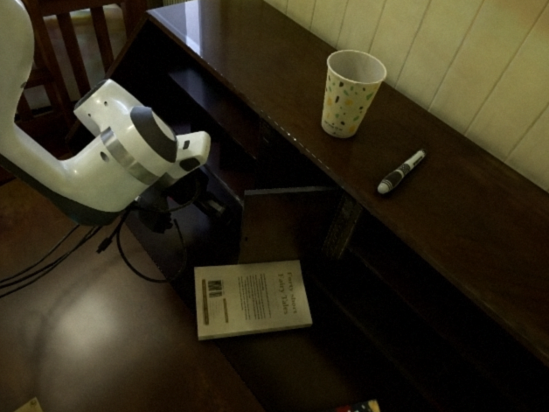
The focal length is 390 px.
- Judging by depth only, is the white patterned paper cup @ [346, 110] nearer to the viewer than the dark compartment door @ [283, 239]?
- Yes.
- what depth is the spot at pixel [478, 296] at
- 485 mm.
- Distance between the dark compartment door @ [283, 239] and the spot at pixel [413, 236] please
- 235 mm.
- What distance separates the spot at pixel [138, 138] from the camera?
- 514 mm.
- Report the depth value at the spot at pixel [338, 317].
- 720 mm.
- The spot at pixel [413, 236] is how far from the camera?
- 534 mm.
